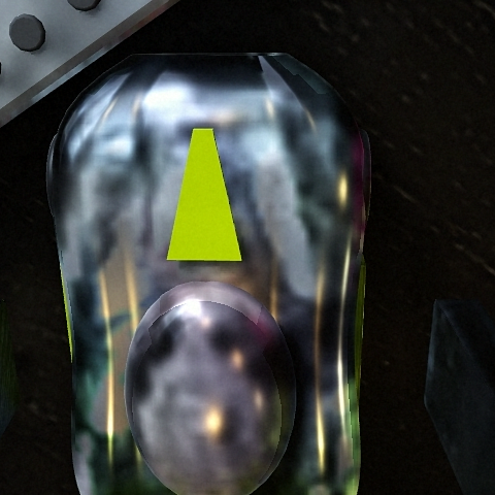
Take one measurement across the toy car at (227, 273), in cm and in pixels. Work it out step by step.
Actual size ≈ 5.0 cm
Edge pixels: (60, 273), (365, 273)
Size in the image = 365 - 60 = 305 px
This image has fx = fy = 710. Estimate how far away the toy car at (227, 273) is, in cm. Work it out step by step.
Distance from the camera = focal length * actual size / size in the image = 710 * 5.0 / 305 = 11.6 cm
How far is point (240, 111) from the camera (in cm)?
11.1
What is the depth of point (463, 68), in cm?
12.2
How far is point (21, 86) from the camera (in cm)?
11.7
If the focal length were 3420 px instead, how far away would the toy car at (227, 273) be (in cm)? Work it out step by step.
Distance from the camera = focal length * actual size / size in the image = 3420 * 5.0 / 305 = 56.1 cm
